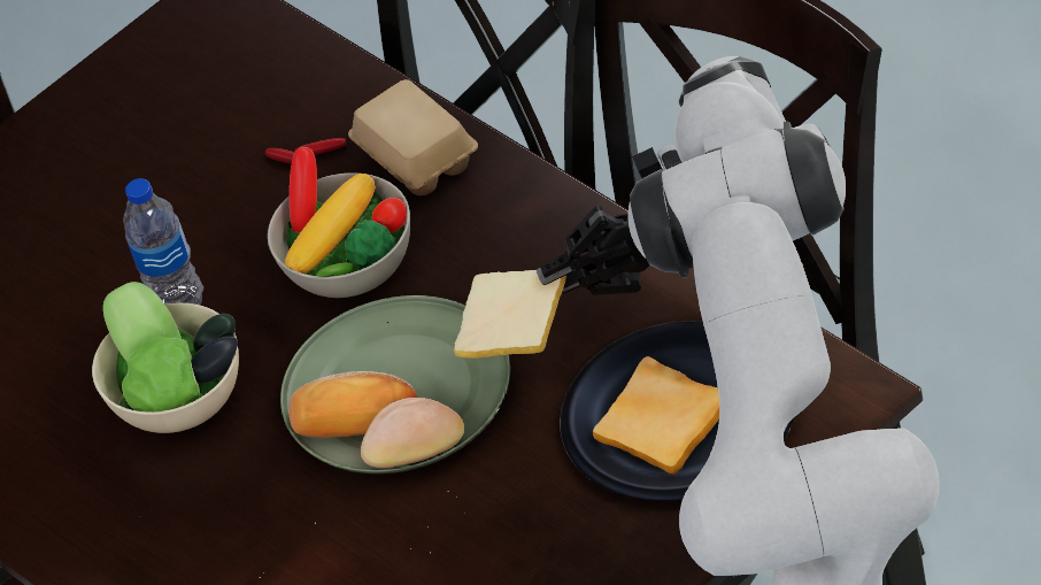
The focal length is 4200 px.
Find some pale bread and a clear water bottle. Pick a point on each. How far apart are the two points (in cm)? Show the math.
Pale bread: pixel (431, 423), depth ≈ 465.0 cm
Clear water bottle: pixel (162, 229), depth ≈ 477.2 cm
Gap across the image ≈ 38.3 cm
Depth gap = 477.2 - 465.0 = 12.2 cm
Straight-line distance = √(gap across the image² + depth gap²) = √(38.3² + 12.2²) = 40.2 cm
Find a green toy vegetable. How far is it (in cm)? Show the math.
Position in the image: (171, 376)
Opposite edges: (121, 383), (191, 366)
Span in the image = √((191 - 121)² + (383 - 366)²) = 72 px
Physical span ≈ 8.4 cm
Distance from the camera = focal length × physical span / span in the image = 4200 × 8.4 / 72 = 490.0 cm
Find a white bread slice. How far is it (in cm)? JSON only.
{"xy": [525, 312], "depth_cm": 467.8}
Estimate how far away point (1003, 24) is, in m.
6.062
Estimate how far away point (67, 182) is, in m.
5.072
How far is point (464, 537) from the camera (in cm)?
461.1
